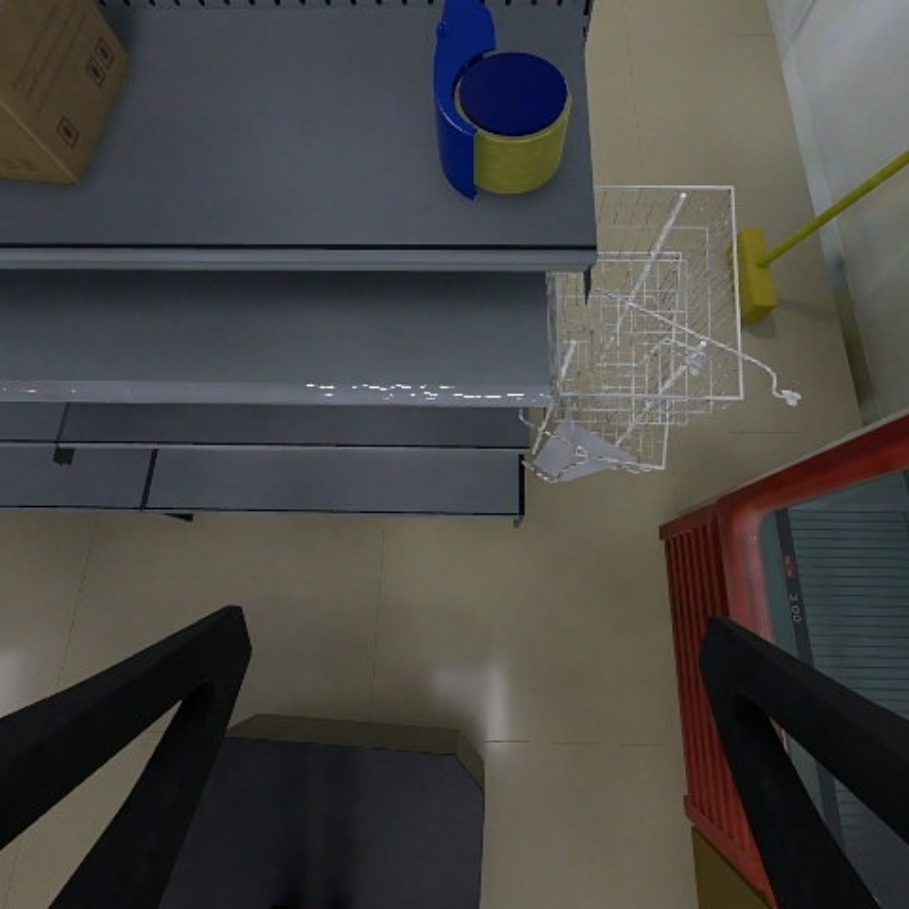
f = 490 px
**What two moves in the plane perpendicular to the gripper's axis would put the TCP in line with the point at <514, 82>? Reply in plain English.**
You'd move 23 mm right and 180 mm up.

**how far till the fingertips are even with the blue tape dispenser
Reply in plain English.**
349 mm in the pointing direction.

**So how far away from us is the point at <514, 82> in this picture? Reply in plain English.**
I'd say 363 mm.

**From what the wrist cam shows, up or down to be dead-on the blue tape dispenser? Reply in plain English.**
It's up.

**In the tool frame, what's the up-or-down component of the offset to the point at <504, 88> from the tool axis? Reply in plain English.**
Looks like 176 mm up.

